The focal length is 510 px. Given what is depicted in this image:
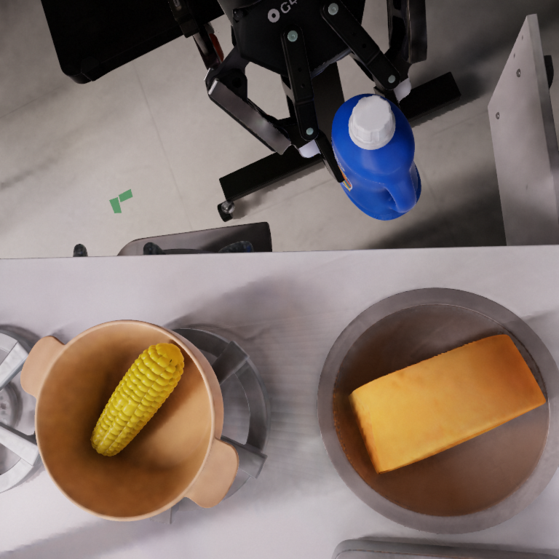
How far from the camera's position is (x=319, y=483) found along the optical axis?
0.358 meters

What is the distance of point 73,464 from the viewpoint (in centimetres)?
33.0

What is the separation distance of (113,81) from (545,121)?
1.318 metres

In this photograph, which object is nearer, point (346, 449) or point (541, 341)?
point (541, 341)

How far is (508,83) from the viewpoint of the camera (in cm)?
53.8

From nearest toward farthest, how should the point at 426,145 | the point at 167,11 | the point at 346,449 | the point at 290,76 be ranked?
the point at 290,76 → the point at 346,449 → the point at 167,11 → the point at 426,145

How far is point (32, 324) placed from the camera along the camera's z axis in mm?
417

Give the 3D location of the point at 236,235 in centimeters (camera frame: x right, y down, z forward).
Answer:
(-5.5, -5.6, 64.2)

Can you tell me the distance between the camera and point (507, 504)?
1.089 ft

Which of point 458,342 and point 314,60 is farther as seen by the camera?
point 458,342

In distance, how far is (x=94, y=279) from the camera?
410 mm

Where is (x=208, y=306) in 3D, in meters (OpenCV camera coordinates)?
(-0.055, 0.020, 0.389)

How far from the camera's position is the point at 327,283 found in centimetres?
37.3

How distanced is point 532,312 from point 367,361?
12.2 centimetres

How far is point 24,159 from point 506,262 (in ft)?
4.947

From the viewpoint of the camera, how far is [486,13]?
49.51 inches

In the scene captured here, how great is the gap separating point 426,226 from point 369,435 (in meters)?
0.977
